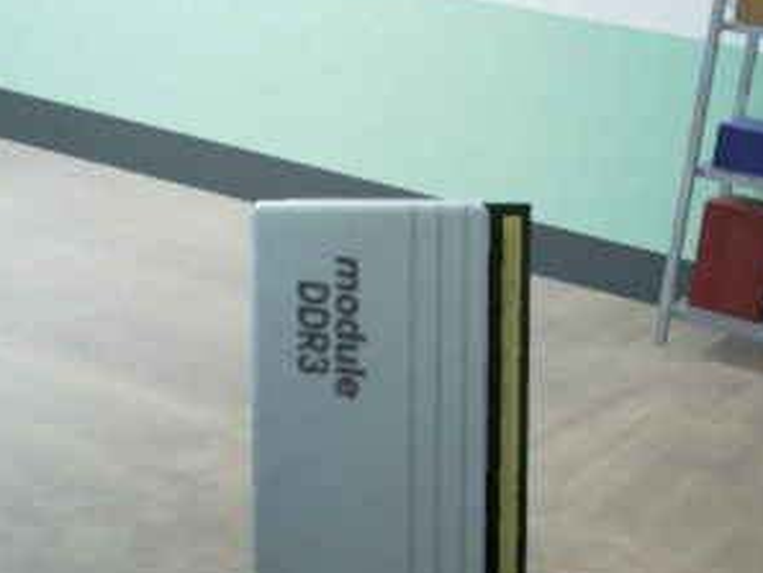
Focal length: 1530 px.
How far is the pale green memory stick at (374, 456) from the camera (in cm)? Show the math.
Real size ≈ 3.1 cm
Edge pixels: (252, 456), (526, 456)
Apparent size = 526 − 252 = 274 px
Depth = focal length × real size / apparent size = 1530 × 3.1 / 274 = 17.3 cm
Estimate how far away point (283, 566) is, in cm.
17.1
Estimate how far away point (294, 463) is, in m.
0.17
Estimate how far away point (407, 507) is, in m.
0.17
